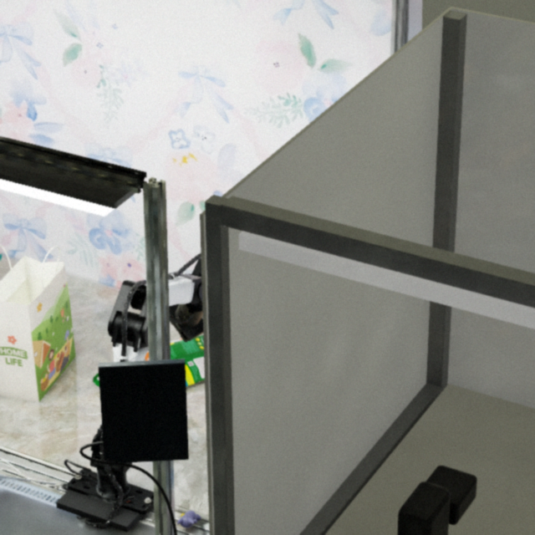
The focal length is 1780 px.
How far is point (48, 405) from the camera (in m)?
4.193
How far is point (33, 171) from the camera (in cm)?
320.2
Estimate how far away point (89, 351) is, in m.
4.391
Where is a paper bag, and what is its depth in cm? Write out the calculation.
Location: (32, 327)
Endpoints: (38, 260), (38, 402)
Size in the image = 402 − 260 = 142 px
Actual size ≈ 34.0 cm
Distance = focal length × actual size / size in the image = 1780 × 34.0 / 142 = 426.2 cm
